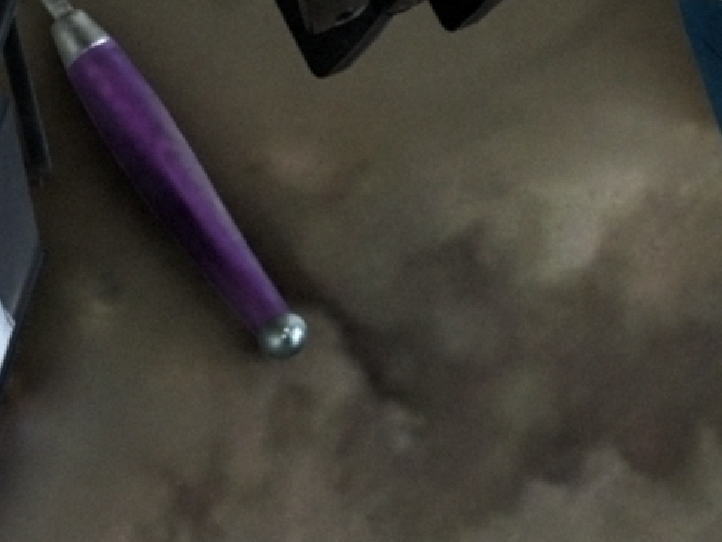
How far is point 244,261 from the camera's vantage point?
836mm

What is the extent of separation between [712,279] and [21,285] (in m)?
0.154

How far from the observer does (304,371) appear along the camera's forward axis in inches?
33.05

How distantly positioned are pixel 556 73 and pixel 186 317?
4.02 inches

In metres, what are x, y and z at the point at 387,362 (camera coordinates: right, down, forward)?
(0.006, 0.020, 0.840)

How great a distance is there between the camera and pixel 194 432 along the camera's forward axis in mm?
835

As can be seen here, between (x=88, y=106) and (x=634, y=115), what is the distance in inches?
4.89

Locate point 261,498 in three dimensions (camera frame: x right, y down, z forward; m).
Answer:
(-0.022, 0.050, 0.829)

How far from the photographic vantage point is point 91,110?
33.56 inches

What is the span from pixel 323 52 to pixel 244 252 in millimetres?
95

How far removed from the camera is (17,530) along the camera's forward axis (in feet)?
2.717

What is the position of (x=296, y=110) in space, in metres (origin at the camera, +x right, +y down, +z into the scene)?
(-0.015, -0.037, 0.862)

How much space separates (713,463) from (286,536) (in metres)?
0.095

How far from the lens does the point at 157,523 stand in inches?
32.60

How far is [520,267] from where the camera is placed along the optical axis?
84.7cm

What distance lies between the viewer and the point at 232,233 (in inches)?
33.04

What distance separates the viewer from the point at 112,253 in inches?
33.48
